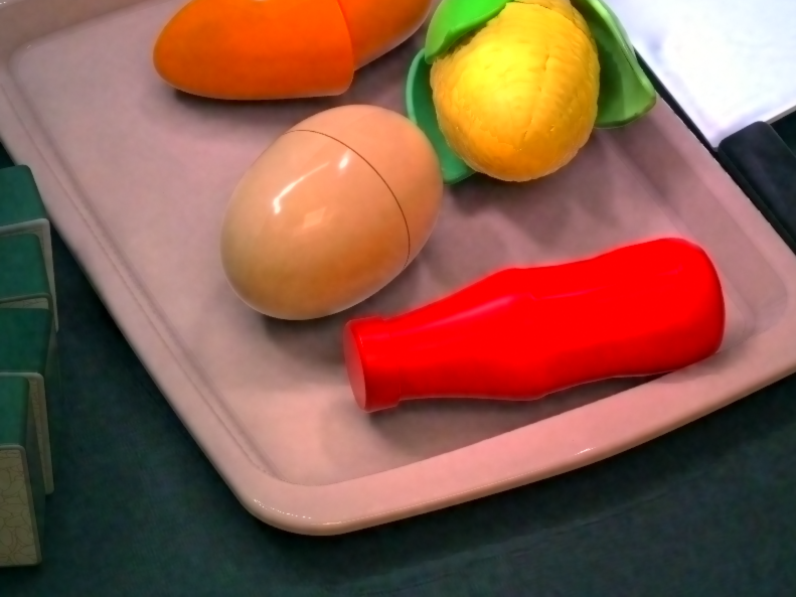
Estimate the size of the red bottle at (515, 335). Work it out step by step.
True size ≈ 8.5 cm
Edge pixels: (347, 369), (722, 294)
Size in the image = √((722 − 347)² + (369 − 294)²) = 382 px
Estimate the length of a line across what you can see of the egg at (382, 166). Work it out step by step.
True size ≈ 3.6 cm
Edge pixels: (331, 108), (434, 226)
Size in the image = √((434 − 331)² + (226 − 108)²) = 157 px
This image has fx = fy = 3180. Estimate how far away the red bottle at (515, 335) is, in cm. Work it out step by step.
Depth = focal length × true size ÷ size in the image = 3180 × 8.5 ÷ 382 = 70.8 cm
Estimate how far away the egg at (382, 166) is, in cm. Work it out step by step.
Depth = focal length × true size ÷ size in the image = 3180 × 3.6 ÷ 157 = 72.9 cm
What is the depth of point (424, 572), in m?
0.684
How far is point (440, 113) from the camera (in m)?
0.755
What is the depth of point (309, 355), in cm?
73.0
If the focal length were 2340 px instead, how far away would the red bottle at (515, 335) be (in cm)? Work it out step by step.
Depth = focal length × true size ÷ size in the image = 2340 × 8.5 ÷ 382 = 52.1 cm
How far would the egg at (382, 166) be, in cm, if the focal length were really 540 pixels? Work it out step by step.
Depth = focal length × true size ÷ size in the image = 540 × 3.6 ÷ 157 = 12.4 cm
